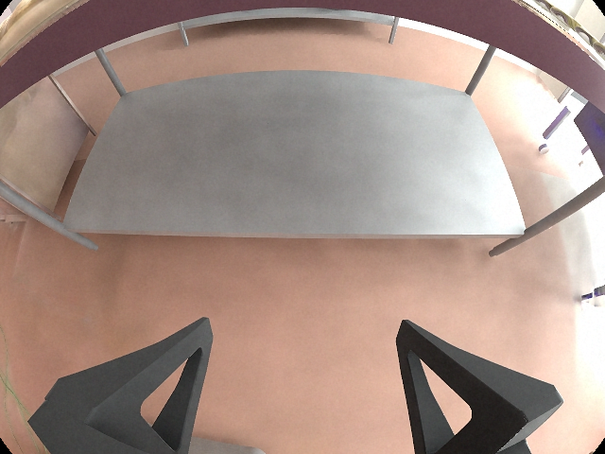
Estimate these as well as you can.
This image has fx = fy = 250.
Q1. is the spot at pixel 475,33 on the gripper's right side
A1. yes

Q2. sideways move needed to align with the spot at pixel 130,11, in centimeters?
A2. left 10.3

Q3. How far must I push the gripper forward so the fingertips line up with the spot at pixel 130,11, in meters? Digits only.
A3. 0.040

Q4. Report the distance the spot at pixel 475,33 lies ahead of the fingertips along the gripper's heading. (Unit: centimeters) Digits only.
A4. 5.1

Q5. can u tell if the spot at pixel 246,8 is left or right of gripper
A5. left

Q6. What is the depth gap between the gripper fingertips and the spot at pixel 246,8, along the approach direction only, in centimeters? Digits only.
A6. 5.2

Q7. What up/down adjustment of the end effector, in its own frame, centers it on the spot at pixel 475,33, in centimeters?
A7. up 16.0

